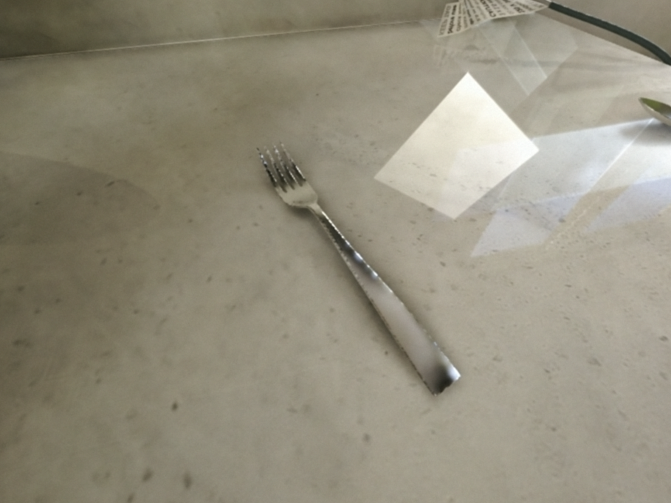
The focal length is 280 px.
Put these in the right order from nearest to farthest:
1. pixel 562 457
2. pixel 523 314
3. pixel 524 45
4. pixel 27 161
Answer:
pixel 562 457 < pixel 523 314 < pixel 27 161 < pixel 524 45

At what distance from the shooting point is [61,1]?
34.3cm

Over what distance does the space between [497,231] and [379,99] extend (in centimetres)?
19.2

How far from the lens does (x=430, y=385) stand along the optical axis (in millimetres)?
126

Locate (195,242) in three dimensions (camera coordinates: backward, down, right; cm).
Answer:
(-17.8, -0.6, -8.9)

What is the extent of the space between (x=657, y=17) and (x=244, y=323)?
95.9cm

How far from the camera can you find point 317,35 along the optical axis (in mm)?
414

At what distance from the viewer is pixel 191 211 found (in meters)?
0.194

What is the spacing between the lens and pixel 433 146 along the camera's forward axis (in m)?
0.235

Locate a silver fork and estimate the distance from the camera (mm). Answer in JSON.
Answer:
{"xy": [419, 344], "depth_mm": 134}

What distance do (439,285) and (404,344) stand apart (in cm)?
4.2

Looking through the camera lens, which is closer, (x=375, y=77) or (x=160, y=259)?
(x=160, y=259)

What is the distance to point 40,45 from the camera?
0.370 metres

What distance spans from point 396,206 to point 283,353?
0.391 feet

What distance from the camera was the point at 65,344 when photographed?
141 millimetres

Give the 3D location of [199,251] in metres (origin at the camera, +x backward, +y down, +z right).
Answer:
(-0.173, 0.000, -0.084)

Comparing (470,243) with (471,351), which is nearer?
(471,351)

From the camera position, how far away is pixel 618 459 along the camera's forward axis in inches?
4.38
